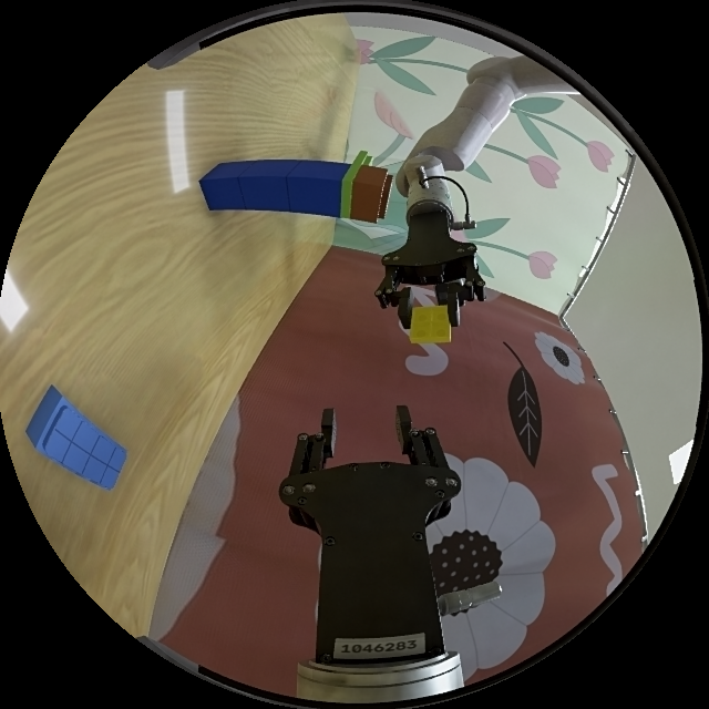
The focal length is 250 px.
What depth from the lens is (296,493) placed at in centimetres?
10.3

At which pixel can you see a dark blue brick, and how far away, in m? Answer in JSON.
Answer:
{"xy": [307, 196], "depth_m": 0.143}

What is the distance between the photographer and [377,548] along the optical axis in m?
0.077

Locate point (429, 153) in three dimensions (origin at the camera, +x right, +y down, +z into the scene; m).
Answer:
(0.119, -0.321, 0.291)

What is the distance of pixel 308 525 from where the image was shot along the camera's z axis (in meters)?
0.106

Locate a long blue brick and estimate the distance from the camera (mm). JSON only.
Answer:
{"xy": [102, 452], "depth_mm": 77}

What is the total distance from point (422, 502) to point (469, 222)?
0.827 ft

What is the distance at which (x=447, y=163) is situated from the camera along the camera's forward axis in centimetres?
29.9

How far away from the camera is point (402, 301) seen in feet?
0.621

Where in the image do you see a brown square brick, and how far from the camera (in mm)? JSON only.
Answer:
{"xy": [372, 203], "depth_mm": 141}

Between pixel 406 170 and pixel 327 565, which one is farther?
pixel 406 170

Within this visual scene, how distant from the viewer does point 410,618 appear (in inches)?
1.90

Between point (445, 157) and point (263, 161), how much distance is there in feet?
0.999

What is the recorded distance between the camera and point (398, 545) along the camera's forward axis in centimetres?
7.8

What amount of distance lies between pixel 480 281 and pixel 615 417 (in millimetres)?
683

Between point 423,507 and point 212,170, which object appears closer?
point 423,507

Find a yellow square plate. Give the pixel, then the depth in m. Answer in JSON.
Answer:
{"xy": [427, 322], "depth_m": 0.187}

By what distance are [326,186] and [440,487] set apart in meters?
0.185

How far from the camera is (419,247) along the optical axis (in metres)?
0.211

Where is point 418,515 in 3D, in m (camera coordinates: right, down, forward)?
(0.028, 0.071, 0.090)

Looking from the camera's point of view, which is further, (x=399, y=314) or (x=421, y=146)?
(x=421, y=146)

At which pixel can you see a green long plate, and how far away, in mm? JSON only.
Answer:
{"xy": [346, 184], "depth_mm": 130}
